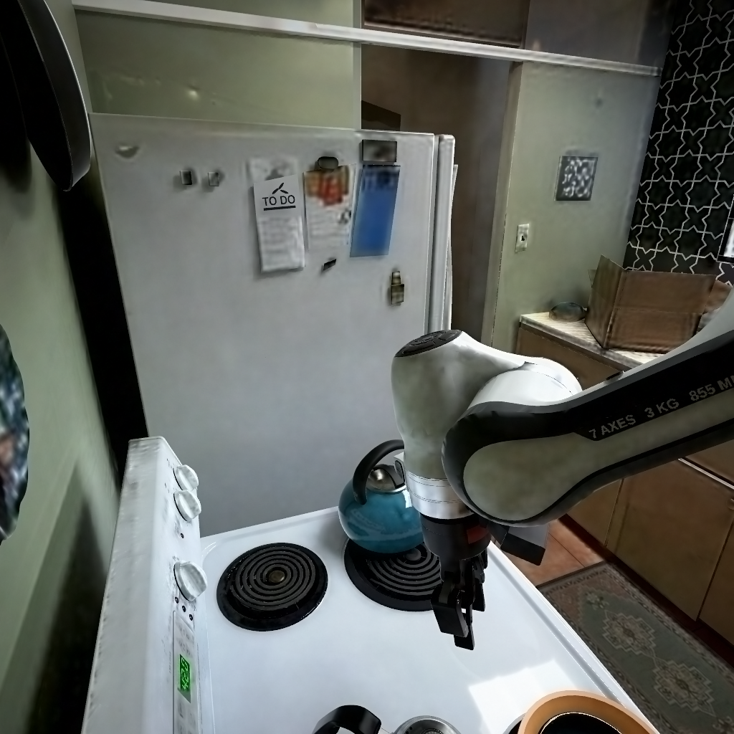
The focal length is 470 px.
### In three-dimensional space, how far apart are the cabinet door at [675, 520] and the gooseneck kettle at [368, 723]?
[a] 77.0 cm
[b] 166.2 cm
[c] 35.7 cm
b

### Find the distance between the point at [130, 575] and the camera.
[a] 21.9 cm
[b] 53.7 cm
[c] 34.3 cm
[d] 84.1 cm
b

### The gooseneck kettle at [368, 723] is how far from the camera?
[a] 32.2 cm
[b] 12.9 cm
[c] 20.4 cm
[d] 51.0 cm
d

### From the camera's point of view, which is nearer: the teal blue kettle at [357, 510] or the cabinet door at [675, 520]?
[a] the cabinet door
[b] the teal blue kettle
b

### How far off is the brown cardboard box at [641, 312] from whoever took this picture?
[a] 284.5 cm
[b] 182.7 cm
b

